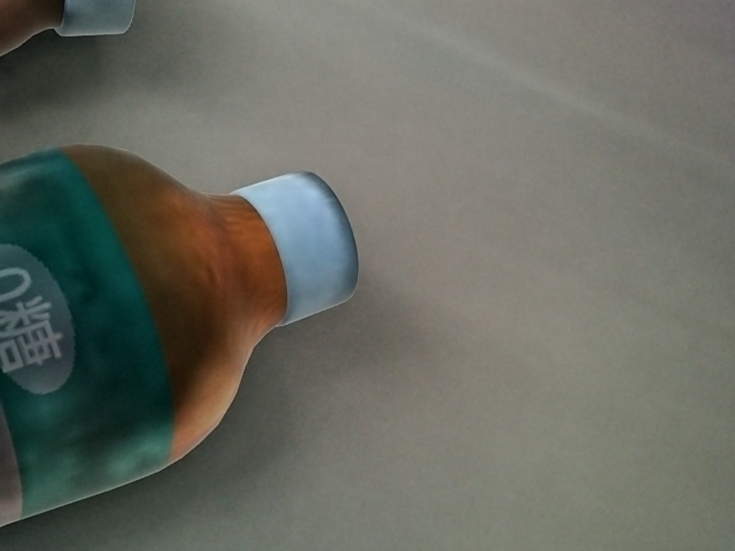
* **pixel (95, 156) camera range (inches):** 8.3
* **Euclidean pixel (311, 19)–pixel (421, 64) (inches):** 1.3
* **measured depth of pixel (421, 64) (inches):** 12.8
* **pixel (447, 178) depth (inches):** 12.1
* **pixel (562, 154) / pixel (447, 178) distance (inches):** 1.4
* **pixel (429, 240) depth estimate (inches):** 11.6
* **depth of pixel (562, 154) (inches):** 12.6
